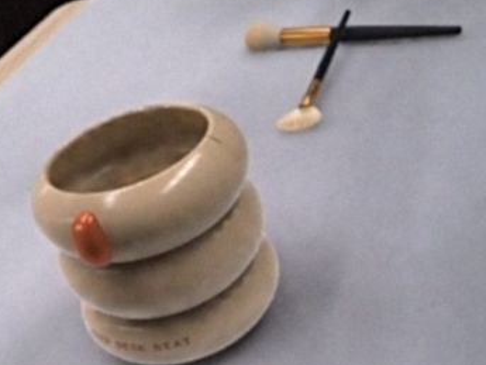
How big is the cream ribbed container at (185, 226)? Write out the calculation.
Actual span ≈ 13.3 cm
Opposite edges: (109, 117), (221, 347)
Apparent span = √((221 − 109)² + (347 − 117)²) = 256 px
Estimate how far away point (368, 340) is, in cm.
35.3
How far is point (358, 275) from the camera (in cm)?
39.1
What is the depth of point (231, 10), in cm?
79.0
